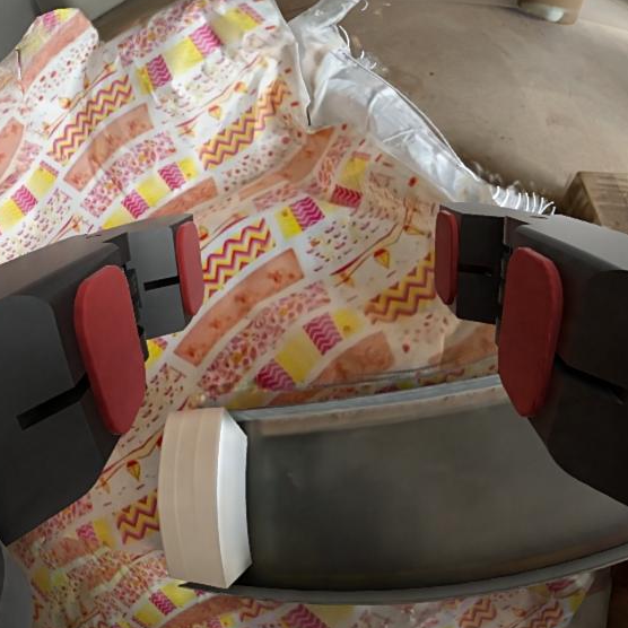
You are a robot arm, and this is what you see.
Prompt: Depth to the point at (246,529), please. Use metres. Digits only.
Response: 0.352

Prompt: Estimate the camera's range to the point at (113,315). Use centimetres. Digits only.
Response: 7.6

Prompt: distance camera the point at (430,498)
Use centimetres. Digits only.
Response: 32.4

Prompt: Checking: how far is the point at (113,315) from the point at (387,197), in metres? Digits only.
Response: 0.415

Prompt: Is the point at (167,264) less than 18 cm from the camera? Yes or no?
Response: Yes

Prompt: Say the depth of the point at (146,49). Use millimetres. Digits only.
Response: 407

